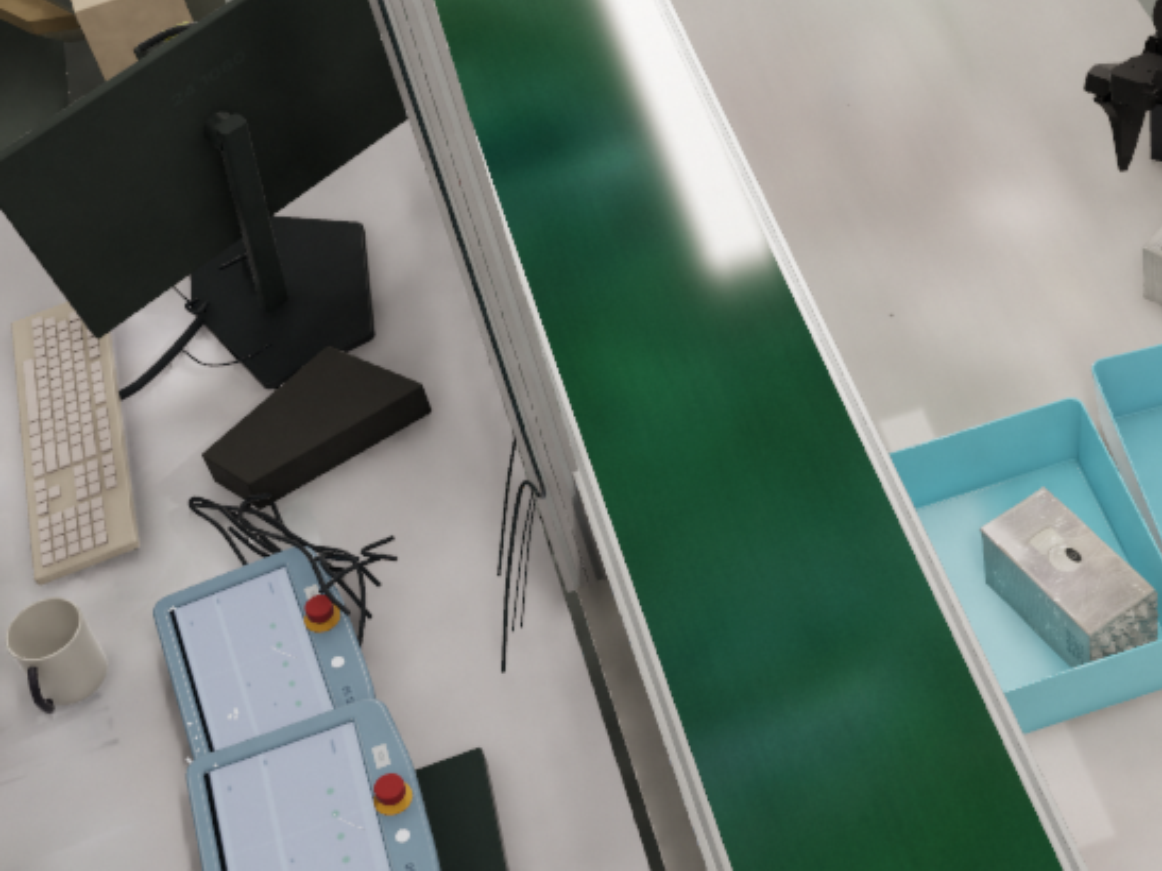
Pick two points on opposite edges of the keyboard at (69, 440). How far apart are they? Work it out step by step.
Physical span ~ 13.2 cm
Endpoints: (21, 447), (125, 434)
Span in pixels = sqrt((125 - 21)**2 + (447 - 434)**2) = 105 px
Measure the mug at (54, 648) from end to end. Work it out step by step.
Physical span ~ 11.9 cm
Endpoints: (31, 603), (81, 700)
Span in pixels = sqrt((81 - 31)**2 + (700 - 603)**2) = 109 px
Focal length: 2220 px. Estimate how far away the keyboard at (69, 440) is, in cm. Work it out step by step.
Depth = focal length * physical span / span in pixels = 2220 * 13.2 / 105 = 279.1 cm
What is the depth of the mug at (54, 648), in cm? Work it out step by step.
Depth = focal length * physical span / span in pixels = 2220 * 11.9 / 109 = 242.4 cm
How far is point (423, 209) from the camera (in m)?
2.911
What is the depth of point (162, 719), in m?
2.392
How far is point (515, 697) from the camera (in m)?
2.356
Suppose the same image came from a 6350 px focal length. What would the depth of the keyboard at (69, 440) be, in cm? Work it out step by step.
Depth = focal length * physical span / span in pixels = 6350 * 13.2 / 105 = 798.3 cm
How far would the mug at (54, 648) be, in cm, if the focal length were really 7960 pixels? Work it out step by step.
Depth = focal length * physical span / span in pixels = 7960 * 11.9 / 109 = 869.0 cm
